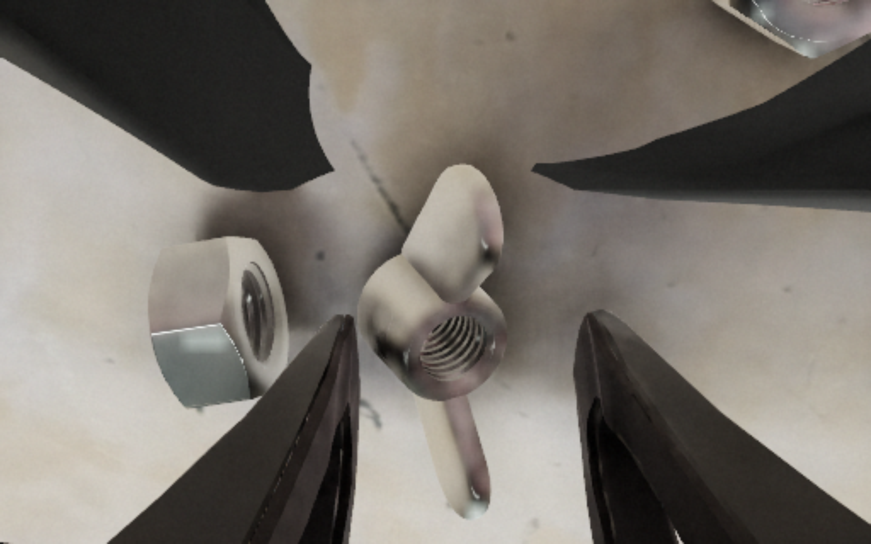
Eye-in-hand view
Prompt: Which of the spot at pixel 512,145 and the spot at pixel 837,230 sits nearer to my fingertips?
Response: the spot at pixel 512,145

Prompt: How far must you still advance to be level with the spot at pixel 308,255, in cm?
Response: 1.4 centimeters

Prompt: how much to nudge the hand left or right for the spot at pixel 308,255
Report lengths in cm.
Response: left by 2.6 centimeters

